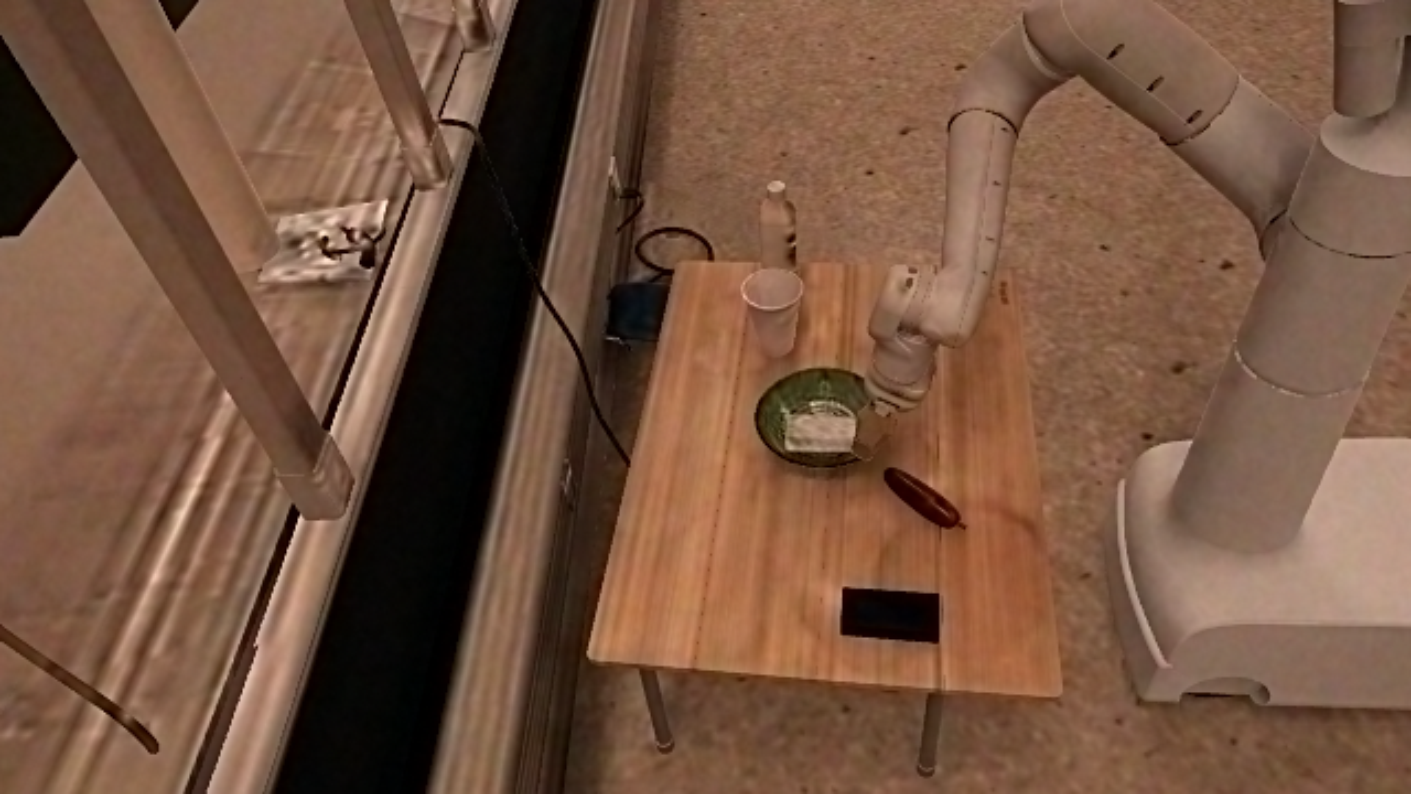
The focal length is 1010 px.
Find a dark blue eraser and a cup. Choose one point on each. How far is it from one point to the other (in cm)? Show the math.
Dark blue eraser: at (878, 623), depth ~ 130.1 cm
Cup: at (777, 298), depth ~ 166.9 cm
Difference in the image plane ~ 46.3 cm
Depth difference = 166.9 - 130.1 = 36.8 cm
Distance = sqrt(difference in the image plane**2 + depth difference**2) = sqrt(46.3**2 + 36.8**2) = 59.1 cm
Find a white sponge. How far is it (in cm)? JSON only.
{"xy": [836, 433], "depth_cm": 149.8}
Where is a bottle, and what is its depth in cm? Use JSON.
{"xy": [777, 226], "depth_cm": 166.9}
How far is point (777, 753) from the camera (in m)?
1.690
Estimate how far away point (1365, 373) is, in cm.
125.0
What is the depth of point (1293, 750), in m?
1.615
